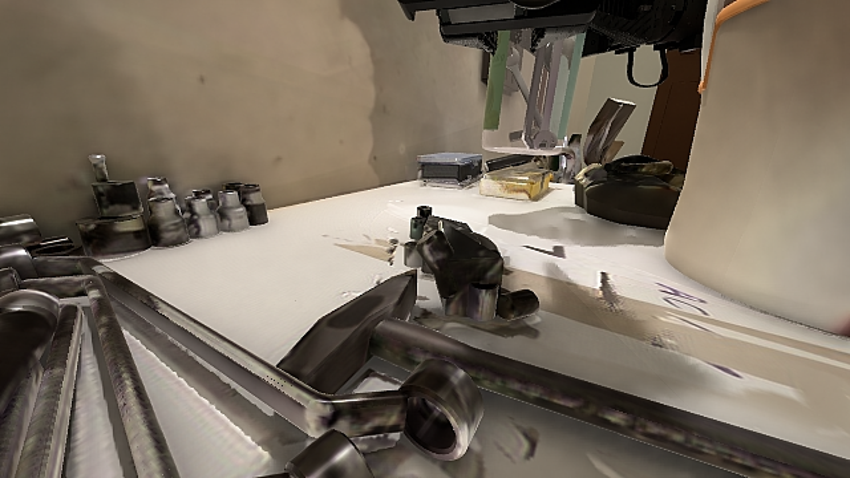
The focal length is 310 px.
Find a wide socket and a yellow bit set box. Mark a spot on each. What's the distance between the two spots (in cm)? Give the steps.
Wide socket: at (118, 227), depth ≈ 21.8 cm
Yellow bit set box: at (522, 181), depth ≈ 45.1 cm
Offset in the image plane ≈ 37.1 cm
Depth offset = 45.1 - 21.8 = 23.3 cm
Distance = √(offset in the image plane² + depth offset²) = √(37.1² + 23.3²) = 43.8 cm
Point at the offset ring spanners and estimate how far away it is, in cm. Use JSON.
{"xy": [444, 397], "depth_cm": 8.3}
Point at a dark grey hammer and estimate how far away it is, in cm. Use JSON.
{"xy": [760, 457], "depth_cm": 8.3}
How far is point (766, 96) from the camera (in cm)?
16.5
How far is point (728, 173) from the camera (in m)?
0.19
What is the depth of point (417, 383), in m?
0.09
